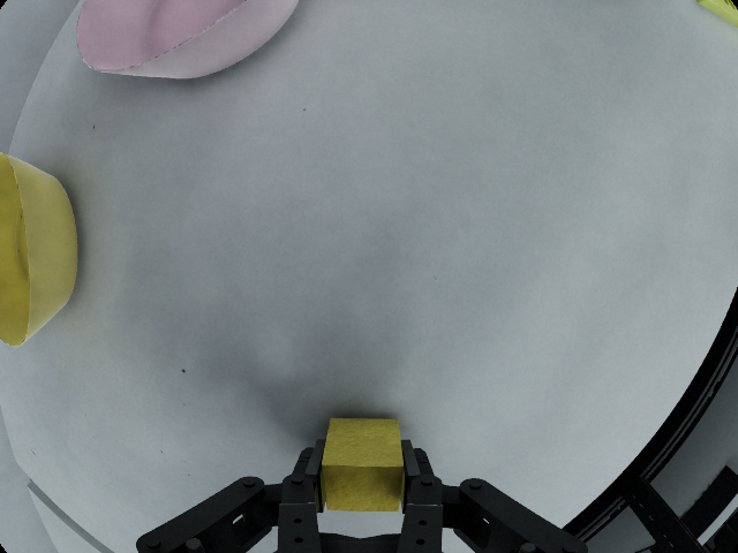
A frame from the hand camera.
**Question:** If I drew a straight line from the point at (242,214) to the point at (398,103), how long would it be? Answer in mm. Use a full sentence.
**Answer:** The point at (242,214) and the point at (398,103) sit about 85 millimetres from each other.

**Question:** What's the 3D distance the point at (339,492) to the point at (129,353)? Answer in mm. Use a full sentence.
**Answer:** Going straight from the point at (339,492) to the point at (129,353) covers 143 millimetres.

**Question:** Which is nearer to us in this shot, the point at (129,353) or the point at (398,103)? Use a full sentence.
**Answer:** Of the point at (129,353) and the point at (398,103), the one in front from the camera's view is the point at (398,103).

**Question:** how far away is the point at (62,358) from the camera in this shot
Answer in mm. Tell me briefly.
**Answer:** The point at (62,358) is at a depth of 150 millimetres.

